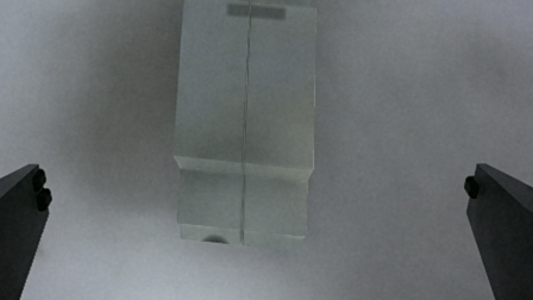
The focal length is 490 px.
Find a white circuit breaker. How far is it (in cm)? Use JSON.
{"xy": [221, 114], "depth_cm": 11.5}
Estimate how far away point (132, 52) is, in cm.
17.0
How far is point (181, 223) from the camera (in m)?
0.123
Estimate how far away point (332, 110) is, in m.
0.167
